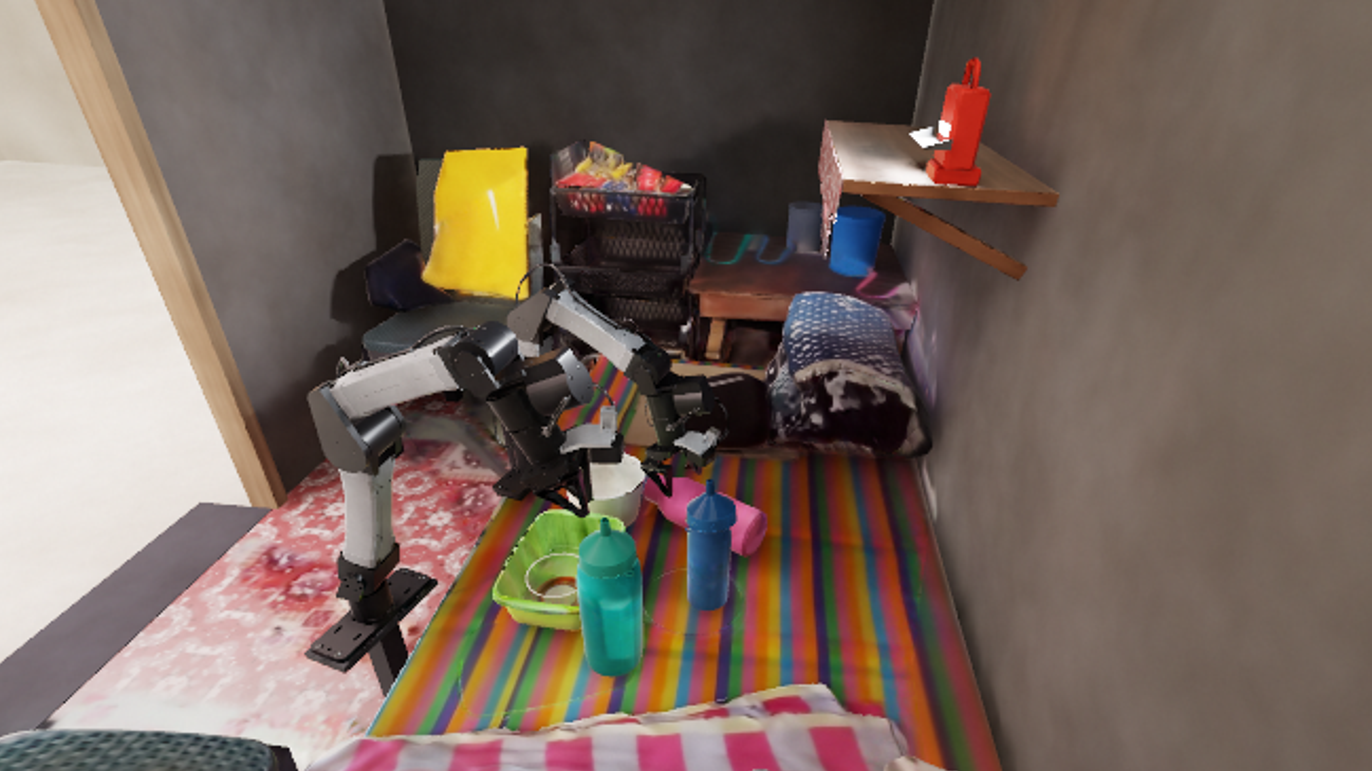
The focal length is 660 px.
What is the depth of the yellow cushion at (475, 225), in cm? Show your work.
Real size ~ 40.8 cm
Edge pixels: (475, 149), (475, 291)
Size in the image = 291 - 149 = 142 px
Depth = focal length * real size / size in the image = 660 * 40.8 / 142 = 189.6 cm
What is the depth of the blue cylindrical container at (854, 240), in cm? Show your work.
Real size ~ 20.3 cm
Edge pixels: (847, 274), (862, 207)
Size in the image = sqrt((862 - 847)**2 + (274 - 207)**2) = 69 px
Depth = focal length * real size / size in the image = 660 * 20.3 / 69 = 194.2 cm
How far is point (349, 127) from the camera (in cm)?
206.4
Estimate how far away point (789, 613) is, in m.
1.193
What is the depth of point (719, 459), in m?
1.594
